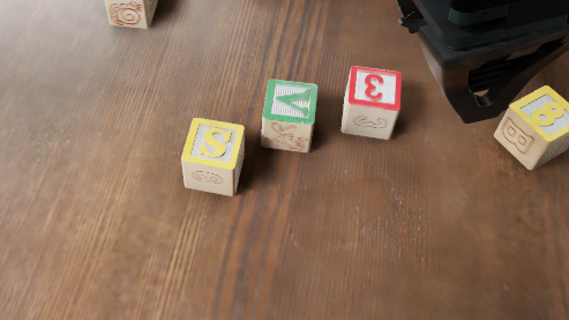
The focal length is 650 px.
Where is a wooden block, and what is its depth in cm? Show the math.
Location: (376, 104)
Endpoints: (367, 136), (377, 69)
Size in the image = sqrt((377 - 367)^2 + (136 - 69)^2) = 68 px
Physical size: about 4.1 cm
Distance from the camera = focal length * physical size / size in the image = 650 * 4.1 / 68 = 39.2 cm
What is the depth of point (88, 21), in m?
0.468
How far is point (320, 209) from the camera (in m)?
0.366
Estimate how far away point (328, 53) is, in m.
0.437
